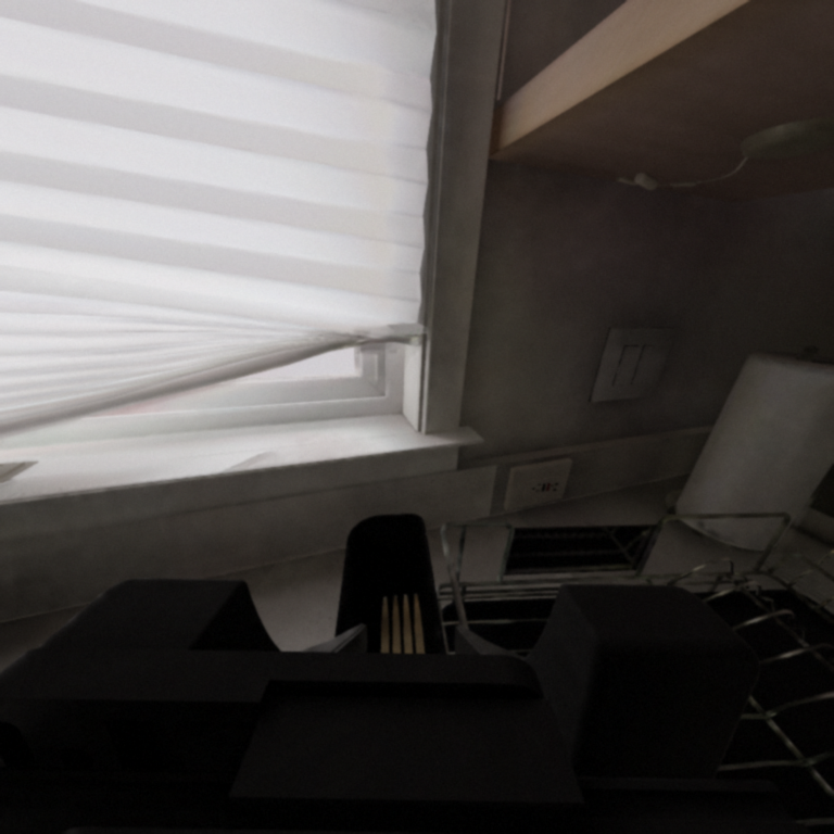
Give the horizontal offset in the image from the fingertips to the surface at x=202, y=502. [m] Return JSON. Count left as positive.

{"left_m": 0.252}

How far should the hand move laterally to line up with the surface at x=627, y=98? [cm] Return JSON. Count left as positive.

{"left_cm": -14.8}

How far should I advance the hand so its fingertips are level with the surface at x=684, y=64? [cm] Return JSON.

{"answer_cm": 13.1}

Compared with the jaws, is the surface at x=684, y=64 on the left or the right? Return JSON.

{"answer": "right"}

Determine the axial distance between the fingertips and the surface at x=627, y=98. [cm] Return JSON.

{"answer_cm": 17.1}

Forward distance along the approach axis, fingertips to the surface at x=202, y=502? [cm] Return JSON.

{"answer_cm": 22.4}

